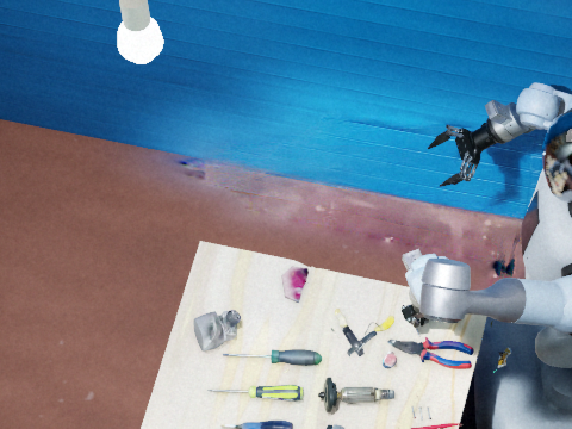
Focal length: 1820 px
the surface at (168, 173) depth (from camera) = 16.3ft
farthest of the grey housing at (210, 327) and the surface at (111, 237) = the surface at (111, 237)
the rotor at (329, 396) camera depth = 13.1ft
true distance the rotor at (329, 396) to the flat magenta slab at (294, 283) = 1.1ft
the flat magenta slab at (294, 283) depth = 13.8ft
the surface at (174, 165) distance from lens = 16.4ft
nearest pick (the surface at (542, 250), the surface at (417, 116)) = the surface at (542, 250)
